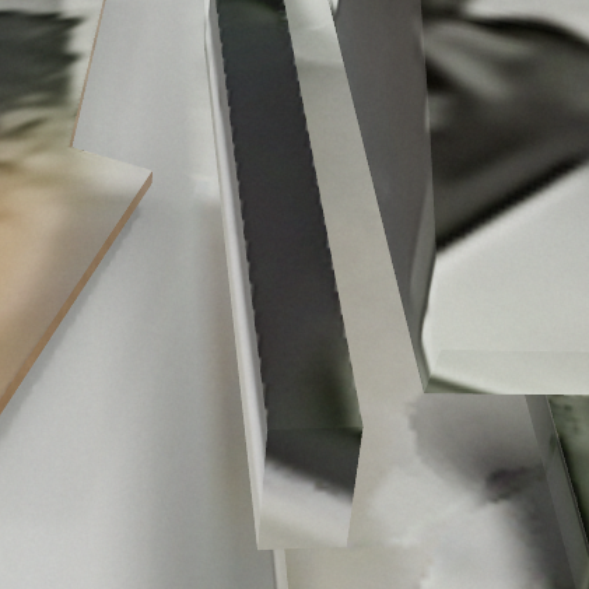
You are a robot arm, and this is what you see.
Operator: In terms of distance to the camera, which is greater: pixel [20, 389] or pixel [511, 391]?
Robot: Pixel [20, 389]
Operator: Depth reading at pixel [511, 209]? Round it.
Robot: 20 cm
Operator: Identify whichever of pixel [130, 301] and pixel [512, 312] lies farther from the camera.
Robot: Pixel [130, 301]
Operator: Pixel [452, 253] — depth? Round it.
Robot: 20 cm
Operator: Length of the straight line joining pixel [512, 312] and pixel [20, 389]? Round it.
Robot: 10 cm
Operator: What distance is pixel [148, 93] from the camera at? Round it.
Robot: 35 cm
